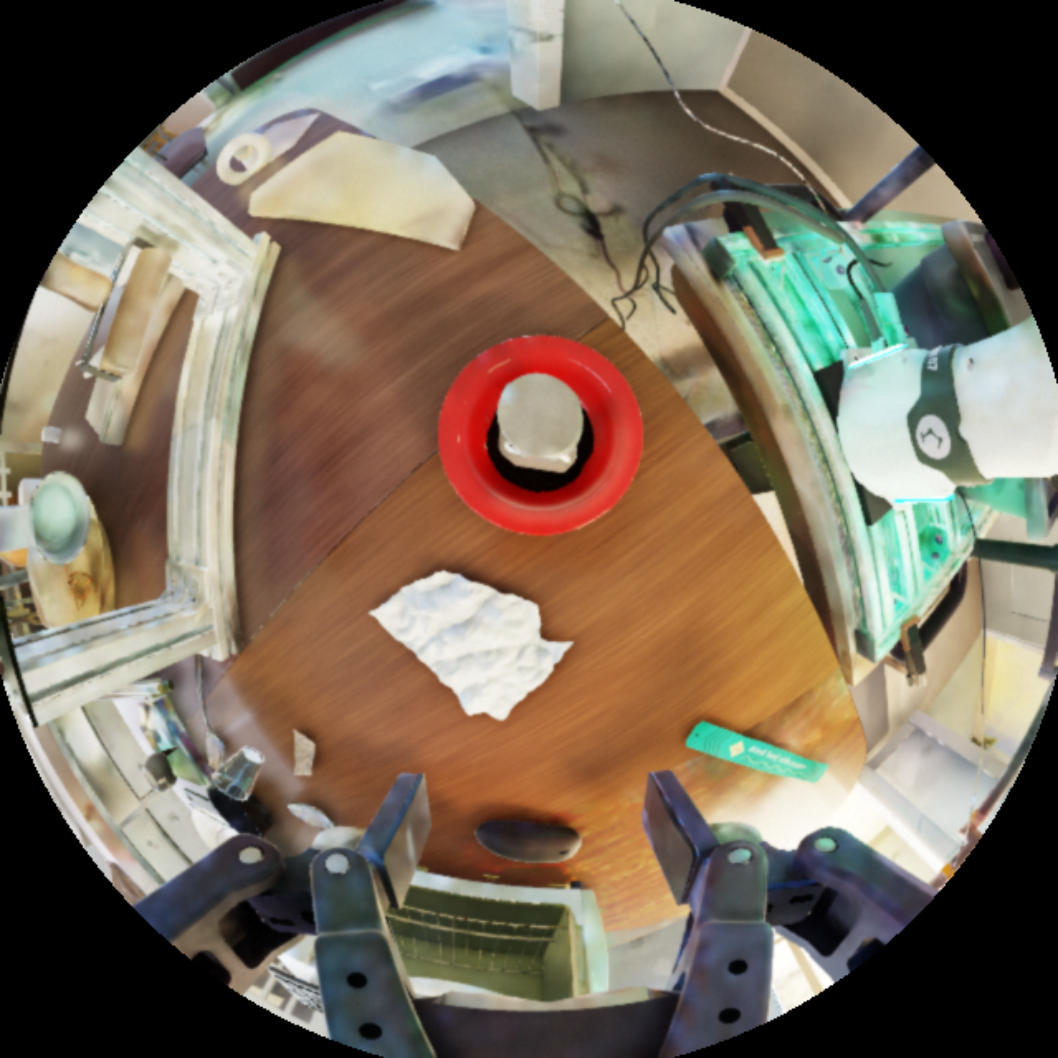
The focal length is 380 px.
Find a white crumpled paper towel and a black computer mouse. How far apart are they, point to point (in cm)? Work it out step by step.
White crumpled paper towel: pixel (503, 645), depth ≈ 30.1 cm
Black computer mouse: pixel (531, 837), depth ≈ 30.3 cm
Offset across the image ≈ 22.7 cm
Depth offset = 30.3 - 30.1 = 0.2 cm
Straight-line distance = √(offset across the image² + depth offset²) = √(22.7² + 0.2²) = 22.7 cm
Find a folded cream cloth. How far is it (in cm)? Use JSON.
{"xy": [349, 197], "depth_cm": 27.2}
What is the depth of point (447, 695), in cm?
32.1
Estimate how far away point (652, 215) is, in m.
0.367
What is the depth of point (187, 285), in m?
0.226
